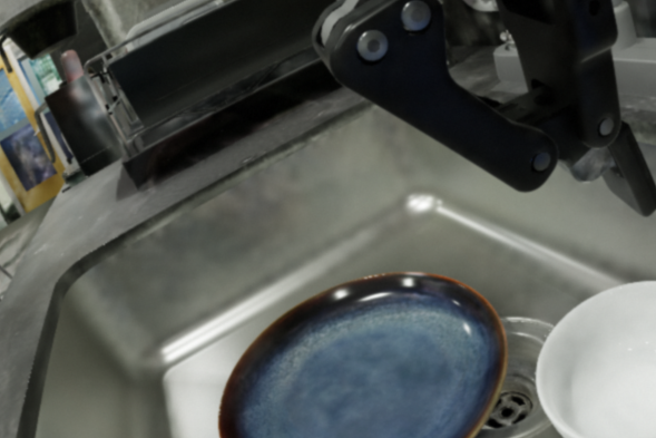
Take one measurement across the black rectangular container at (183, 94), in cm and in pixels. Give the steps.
Physical size: about 16.8 cm
Opposite edges: (205, 0), (270, 123)
Size in pixels = sqrt((270 - 205)^2 + (123 - 0)^2) = 139 px
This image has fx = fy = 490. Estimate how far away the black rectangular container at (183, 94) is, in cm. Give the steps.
Depth = focal length * physical size / size in pixels = 490 * 16.8 / 139 = 59.2 cm
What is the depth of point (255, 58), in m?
0.576
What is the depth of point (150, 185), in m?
0.554
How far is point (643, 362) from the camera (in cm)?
25.3
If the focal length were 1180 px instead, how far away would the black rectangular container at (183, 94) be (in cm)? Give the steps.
Depth = focal length * physical size / size in pixels = 1180 * 16.8 / 139 = 142.6 cm
